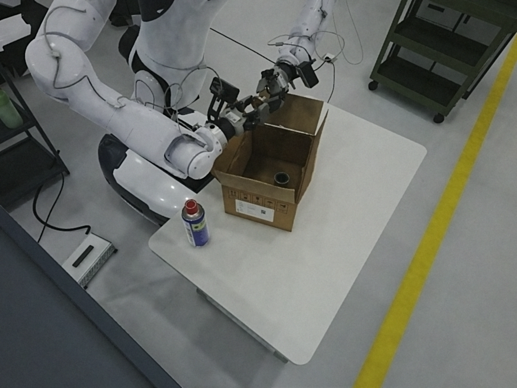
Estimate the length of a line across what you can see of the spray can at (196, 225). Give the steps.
Real size ≈ 6.4 cm
Edge pixels: (185, 228), (206, 223)
Apparent size = sqrt((206 - 185)^2 + (228 - 223)^2) = 22 px
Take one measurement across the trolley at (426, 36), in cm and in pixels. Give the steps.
Real size ≈ 65.1 cm
Edge pixels: (393, 20), (484, 65)
Apparent size = sqrt((484 - 393)^2 + (65 - 20)^2) = 102 px
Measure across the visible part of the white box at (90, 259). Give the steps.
Real size ≈ 14.7 cm
Edge pixels: (77, 247), (99, 267)
Apparent size = sqrt((99 - 77)^2 + (267 - 247)^2) = 30 px
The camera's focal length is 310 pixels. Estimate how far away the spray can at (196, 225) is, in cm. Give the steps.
Depth = focal length * real size / apparent size = 310 * 6.4 / 22 = 90.2 cm
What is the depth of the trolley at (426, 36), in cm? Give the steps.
Depth = focal length * real size / apparent size = 310 * 65.1 / 102 = 197.9 cm
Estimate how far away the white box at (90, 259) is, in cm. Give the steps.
Depth = focal length * real size / apparent size = 310 * 14.7 / 30 = 151.9 cm
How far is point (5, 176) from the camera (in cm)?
173.9
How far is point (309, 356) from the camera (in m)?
0.808
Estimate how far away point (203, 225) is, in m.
0.904
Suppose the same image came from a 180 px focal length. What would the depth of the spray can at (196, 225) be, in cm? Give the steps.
Depth = focal length * real size / apparent size = 180 * 6.4 / 22 = 52.4 cm
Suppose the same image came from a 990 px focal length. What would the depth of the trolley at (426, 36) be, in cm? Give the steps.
Depth = focal length * real size / apparent size = 990 * 65.1 / 102 = 631.9 cm
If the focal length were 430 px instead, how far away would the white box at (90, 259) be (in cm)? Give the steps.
Depth = focal length * real size / apparent size = 430 * 14.7 / 30 = 210.7 cm
